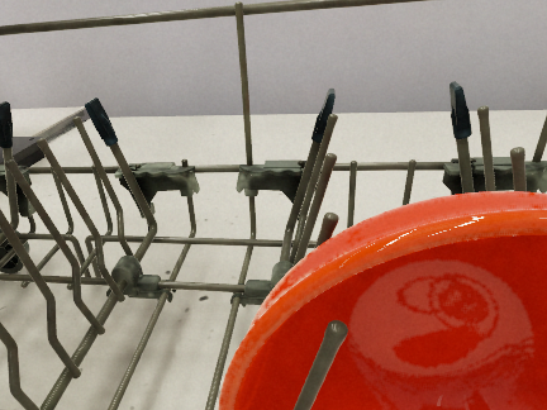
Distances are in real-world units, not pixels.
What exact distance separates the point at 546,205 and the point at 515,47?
59.2 centimetres

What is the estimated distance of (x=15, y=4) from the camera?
2.218ft

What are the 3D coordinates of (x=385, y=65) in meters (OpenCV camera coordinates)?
(0.141, -0.177, 0.626)

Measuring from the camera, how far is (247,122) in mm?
246

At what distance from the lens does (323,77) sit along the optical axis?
64.6 centimetres

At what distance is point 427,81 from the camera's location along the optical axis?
0.626 m

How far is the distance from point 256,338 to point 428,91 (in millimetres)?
606

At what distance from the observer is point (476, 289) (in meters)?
0.134

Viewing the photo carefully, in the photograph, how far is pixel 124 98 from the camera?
714 mm

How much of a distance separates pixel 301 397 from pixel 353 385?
0.056 meters

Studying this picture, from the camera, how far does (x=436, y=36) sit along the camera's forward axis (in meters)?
0.601

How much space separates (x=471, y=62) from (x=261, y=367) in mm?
592

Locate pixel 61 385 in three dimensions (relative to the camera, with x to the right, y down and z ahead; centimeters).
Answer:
(-8.6, 7.3, 16.2)

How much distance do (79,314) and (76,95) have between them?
55.8 centimetres

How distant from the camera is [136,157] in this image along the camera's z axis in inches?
20.57

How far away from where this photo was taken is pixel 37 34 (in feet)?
2.270

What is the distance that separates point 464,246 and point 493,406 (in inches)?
2.19

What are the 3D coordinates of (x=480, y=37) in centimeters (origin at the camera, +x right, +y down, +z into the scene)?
(24.3, -19.5, 59.4)
